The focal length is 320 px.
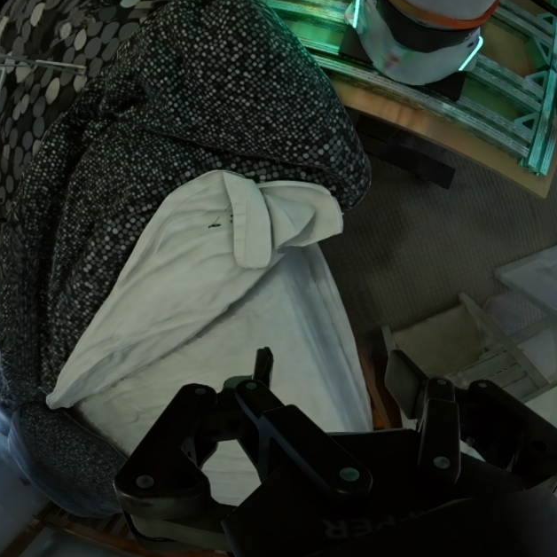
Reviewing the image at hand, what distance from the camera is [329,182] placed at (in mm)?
475

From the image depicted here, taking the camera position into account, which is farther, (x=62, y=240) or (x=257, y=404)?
(x=62, y=240)

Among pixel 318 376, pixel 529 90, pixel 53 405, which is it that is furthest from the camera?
pixel 53 405

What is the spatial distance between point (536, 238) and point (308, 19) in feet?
3.893

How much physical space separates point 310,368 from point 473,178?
3.101 ft

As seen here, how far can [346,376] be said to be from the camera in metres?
0.650

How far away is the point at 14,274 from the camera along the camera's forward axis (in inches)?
15.88

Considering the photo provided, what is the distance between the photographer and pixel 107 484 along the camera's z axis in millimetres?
636

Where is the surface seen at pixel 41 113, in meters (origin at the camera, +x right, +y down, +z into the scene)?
(-0.487, -0.333, 0.471)

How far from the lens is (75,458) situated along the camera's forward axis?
2.005ft

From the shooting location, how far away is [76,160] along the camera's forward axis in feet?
1.353

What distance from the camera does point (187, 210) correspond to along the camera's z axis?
0.446 m

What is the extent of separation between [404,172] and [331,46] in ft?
2.592

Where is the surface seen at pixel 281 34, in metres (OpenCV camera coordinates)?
(0.005, -0.283, 0.298)

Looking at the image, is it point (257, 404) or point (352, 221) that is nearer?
point (257, 404)

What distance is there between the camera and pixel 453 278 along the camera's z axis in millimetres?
1108

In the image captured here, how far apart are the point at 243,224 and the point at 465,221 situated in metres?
0.960
